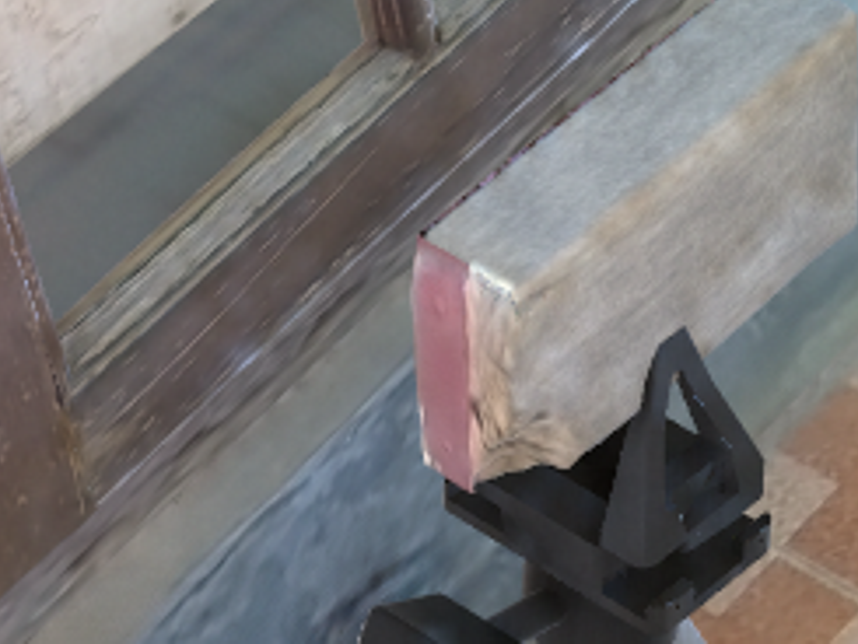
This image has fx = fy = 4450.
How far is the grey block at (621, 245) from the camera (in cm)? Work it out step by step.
True size ≈ 19.3 cm
Edges: (420, 409), (857, 54)
Size in pixels = √((857 - 420)² + (409 - 54)²) = 563 px
Depth = focal length · true size / size in pixels = 4450 · 19.3 / 563 = 152.5 cm
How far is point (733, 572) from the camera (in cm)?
154.3
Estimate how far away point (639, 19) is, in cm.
188.5
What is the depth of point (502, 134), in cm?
183.7
